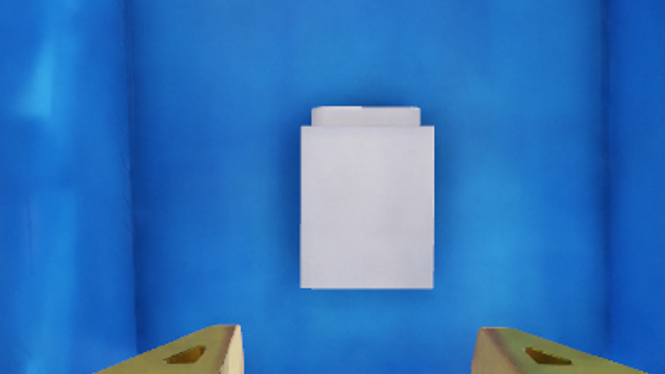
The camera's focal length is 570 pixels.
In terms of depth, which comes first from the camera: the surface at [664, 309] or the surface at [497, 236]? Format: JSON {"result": "surface at [664, 309]"}
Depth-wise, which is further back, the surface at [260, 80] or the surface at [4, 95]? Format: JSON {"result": "surface at [260, 80]"}
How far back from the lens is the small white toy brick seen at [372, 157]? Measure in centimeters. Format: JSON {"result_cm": 13.5}
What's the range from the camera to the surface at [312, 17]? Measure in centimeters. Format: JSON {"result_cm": 14.7}
